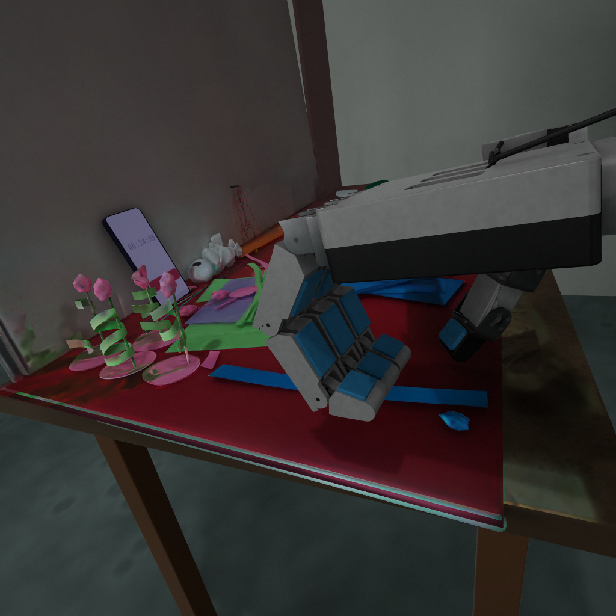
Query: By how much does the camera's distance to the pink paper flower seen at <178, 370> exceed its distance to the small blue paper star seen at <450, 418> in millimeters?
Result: Subtracting the depth of the small blue paper star seen at <450, 418> from that of the pink paper flower seen at <178, 370> gives 135 mm.
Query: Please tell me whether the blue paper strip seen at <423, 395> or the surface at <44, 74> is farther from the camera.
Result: Seen from the camera, of the blue paper strip seen at <423, 395> and the surface at <44, 74> the further one is the surface at <44, 74>.
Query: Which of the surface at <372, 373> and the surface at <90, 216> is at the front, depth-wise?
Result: Between the surface at <372, 373> and the surface at <90, 216>, the one more in the foreground is the surface at <372, 373>.
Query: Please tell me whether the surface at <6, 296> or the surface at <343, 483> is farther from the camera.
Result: Between the surface at <343, 483> and the surface at <6, 296>, the one that lies farther from the camera is the surface at <6, 296>.
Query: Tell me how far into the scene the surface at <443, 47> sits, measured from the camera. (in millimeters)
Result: The distance between the lens and the surface at <443, 47> is 1728 mm.
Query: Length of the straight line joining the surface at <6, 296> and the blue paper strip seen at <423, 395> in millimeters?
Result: Straight-line distance, the surface at <6, 296> to the blue paper strip seen at <423, 395>: 472 mm.
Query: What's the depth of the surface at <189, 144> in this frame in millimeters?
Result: The surface at <189, 144> has a depth from the camera of 732 mm.
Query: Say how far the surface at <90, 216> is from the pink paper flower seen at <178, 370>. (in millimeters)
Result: The Euclidean distance from the surface at <90, 216> to the pink paper flower seen at <178, 370> measures 282 mm.
